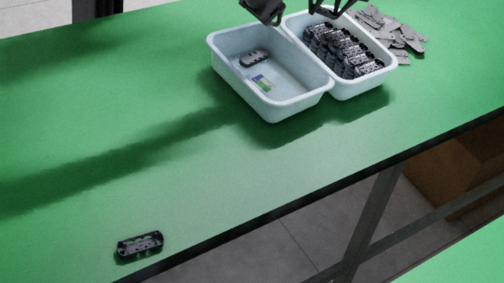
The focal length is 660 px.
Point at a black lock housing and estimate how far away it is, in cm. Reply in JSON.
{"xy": [157, 242], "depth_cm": 120.7}
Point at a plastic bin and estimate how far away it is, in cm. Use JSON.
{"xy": [280, 75], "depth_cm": 164.2}
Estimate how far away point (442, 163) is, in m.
2.32
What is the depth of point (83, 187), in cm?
127.2
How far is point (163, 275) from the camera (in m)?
1.99
